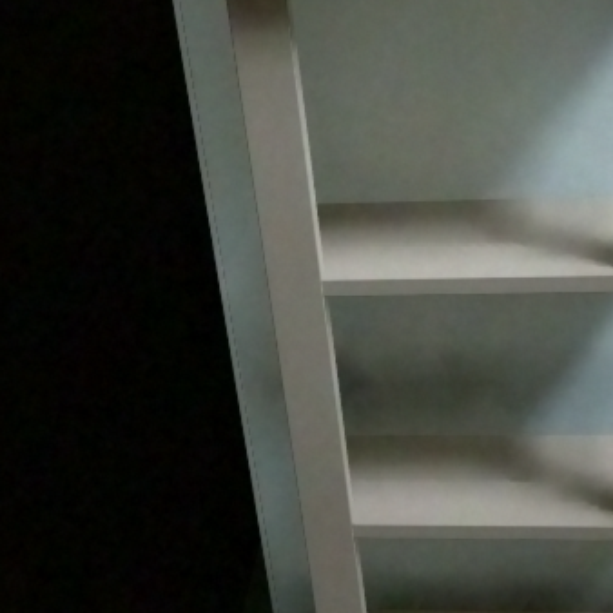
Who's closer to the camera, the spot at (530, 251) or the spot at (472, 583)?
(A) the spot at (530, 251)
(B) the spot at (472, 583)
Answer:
A
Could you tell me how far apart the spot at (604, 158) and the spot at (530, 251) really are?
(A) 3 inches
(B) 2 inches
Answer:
A
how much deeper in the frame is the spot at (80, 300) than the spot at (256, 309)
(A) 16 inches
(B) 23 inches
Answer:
B
